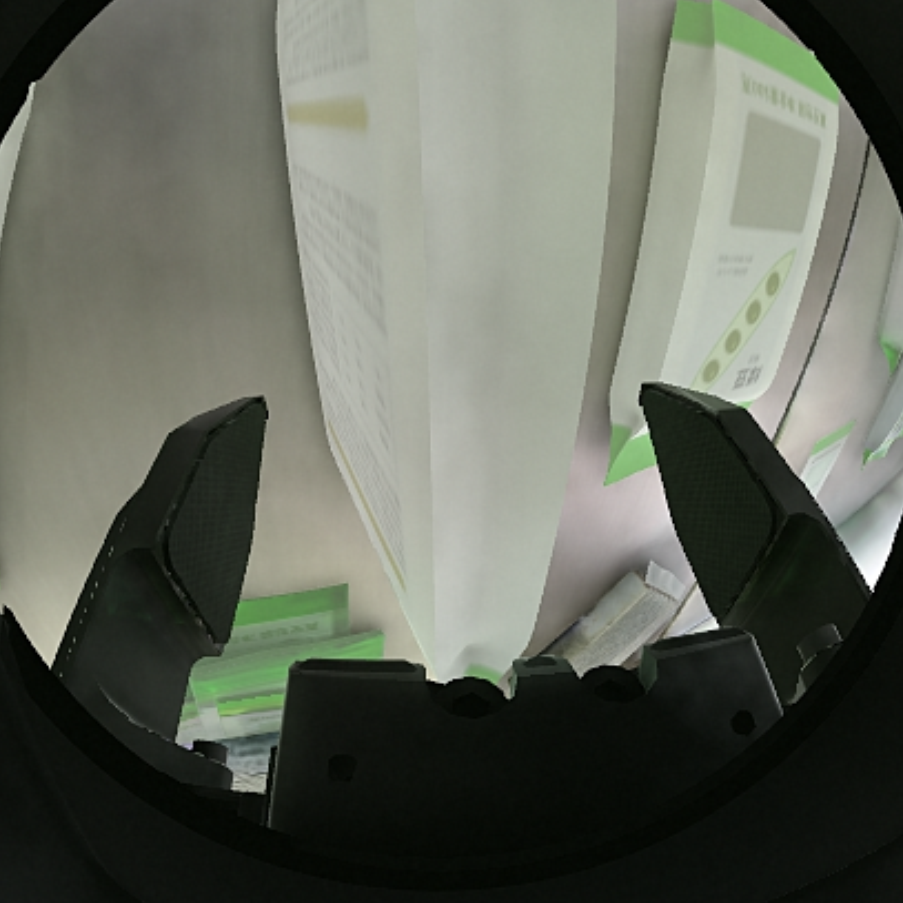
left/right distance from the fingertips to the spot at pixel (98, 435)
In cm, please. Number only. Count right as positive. -14.0
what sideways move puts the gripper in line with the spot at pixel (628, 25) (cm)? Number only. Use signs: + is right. 8.5
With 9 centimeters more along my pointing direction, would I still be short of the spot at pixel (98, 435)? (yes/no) No.
